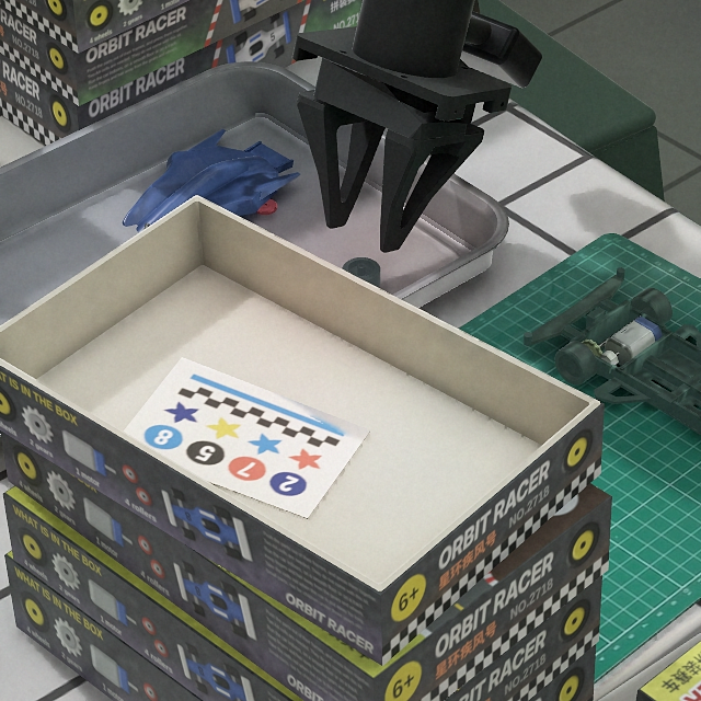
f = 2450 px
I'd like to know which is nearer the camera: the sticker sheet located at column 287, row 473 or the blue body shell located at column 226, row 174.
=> the sticker sheet
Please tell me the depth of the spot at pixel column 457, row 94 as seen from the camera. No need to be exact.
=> 1.2 meters
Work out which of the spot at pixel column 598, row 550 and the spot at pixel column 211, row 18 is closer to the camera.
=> the spot at pixel column 598, row 550
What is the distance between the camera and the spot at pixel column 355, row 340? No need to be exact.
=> 1.1 meters
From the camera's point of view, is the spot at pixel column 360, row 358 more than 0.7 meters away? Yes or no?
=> yes
